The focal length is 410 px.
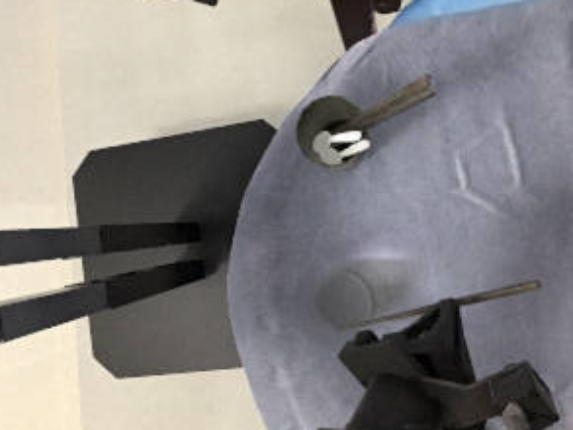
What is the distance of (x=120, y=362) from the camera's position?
3.674 feet

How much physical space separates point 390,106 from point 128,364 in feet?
3.28

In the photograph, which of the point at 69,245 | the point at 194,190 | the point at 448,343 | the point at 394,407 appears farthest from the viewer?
the point at 194,190

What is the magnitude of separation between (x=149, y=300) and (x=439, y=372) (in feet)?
3.11

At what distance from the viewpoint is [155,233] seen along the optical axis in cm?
87.7

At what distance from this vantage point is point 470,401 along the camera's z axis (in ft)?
0.79

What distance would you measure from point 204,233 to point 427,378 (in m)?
0.86

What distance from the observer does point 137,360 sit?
1107mm

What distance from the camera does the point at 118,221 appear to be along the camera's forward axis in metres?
1.12

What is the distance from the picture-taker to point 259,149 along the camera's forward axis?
102.2 centimetres

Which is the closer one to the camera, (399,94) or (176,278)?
(399,94)

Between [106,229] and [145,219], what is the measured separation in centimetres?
36.7

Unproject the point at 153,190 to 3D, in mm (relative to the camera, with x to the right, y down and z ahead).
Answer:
(-337, -63, 1097)

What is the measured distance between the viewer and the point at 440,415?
0.27 meters

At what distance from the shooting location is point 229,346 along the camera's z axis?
3.415 ft

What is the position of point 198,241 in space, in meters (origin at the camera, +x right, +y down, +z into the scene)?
(-0.214, 0.066, 1.049)

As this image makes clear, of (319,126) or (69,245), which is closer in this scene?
(319,126)
